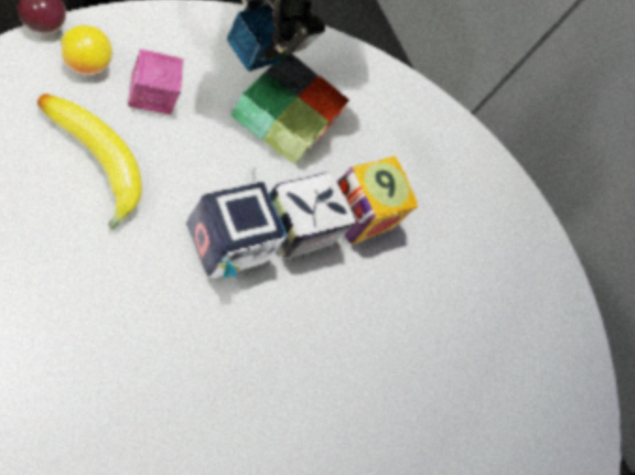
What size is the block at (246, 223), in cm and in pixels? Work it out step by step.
Physical size: about 10.6 cm
Opposite edges: (193, 245), (277, 212)
Apparent size = sqrt((277 - 193)^2 + (245 - 212)^2) = 90 px
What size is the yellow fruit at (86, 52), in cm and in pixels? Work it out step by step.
Physical size: about 6.1 cm
Opposite edges: (86, 24), (86, 75)
Apparent size = 75 - 24 = 51 px
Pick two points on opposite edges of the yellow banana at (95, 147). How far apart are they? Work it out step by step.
Physical size: about 15.3 cm
Opposite edges: (68, 101), (133, 211)
Apparent size = sqrt((133 - 68)^2 + (211 - 101)^2) = 128 px
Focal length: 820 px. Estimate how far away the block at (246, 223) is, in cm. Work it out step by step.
Distance from the camera = focal length * physical size / apparent size = 820 * 10.6 / 90 = 96.6 cm
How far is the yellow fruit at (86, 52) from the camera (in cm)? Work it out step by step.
Distance from the camera = focal length * physical size / apparent size = 820 * 6.1 / 51 = 98.1 cm
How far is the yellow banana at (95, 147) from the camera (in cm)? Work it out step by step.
Distance from the camera = focal length * physical size / apparent size = 820 * 15.3 / 128 = 98.0 cm
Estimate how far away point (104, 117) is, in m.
1.005
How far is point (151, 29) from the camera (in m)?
1.101
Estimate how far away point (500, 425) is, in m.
1.060
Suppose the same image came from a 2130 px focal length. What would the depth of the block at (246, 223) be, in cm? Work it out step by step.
Distance from the camera = focal length * physical size / apparent size = 2130 * 10.6 / 90 = 250.9 cm
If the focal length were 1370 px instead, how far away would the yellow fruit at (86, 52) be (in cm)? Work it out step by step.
Distance from the camera = focal length * physical size / apparent size = 1370 * 6.1 / 51 = 163.9 cm
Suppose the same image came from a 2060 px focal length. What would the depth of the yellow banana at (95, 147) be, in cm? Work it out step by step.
Distance from the camera = focal length * physical size / apparent size = 2060 * 15.3 / 128 = 246.2 cm
